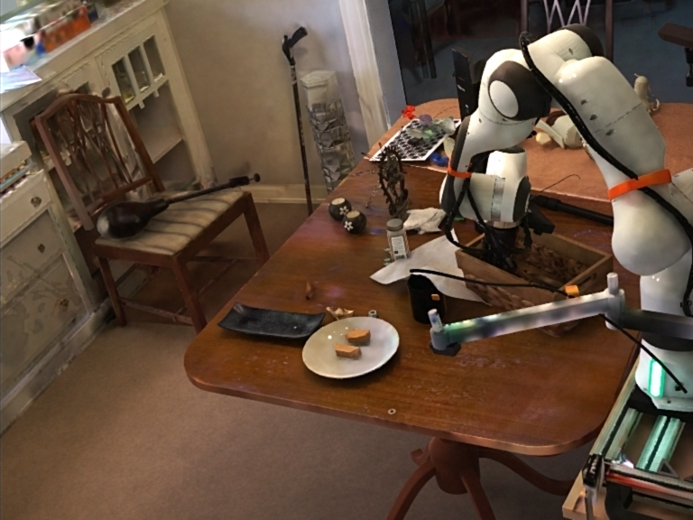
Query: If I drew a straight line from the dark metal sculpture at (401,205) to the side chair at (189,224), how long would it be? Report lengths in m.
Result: 1.20
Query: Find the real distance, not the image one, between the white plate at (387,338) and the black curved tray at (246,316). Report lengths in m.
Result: 0.39
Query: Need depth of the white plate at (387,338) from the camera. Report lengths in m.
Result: 2.10
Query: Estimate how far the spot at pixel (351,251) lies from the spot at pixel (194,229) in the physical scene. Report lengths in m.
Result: 1.14
